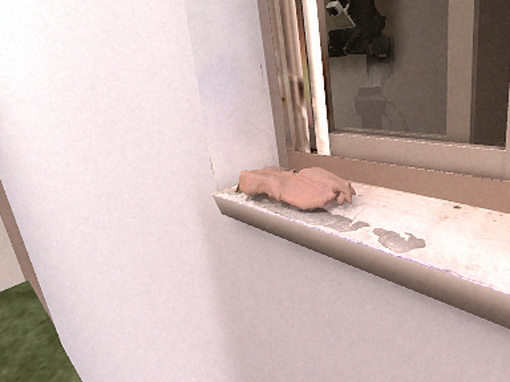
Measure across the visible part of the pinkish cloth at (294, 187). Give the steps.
Actual size ≈ 24.3 cm
Endpoints: (237, 186), (353, 189)
Size in pixels = √((353 - 237)² + (189 - 186)²) = 116 px
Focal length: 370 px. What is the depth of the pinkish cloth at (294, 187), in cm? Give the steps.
Depth = focal length × actual size / size in pixels = 370 × 24.3 / 116 = 77.5 cm
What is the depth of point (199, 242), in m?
1.065
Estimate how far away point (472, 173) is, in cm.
63.0
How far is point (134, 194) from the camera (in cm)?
134.6
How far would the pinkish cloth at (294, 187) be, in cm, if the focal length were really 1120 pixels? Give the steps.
Depth = focal length × actual size / size in pixels = 1120 × 24.3 / 116 = 234.6 cm
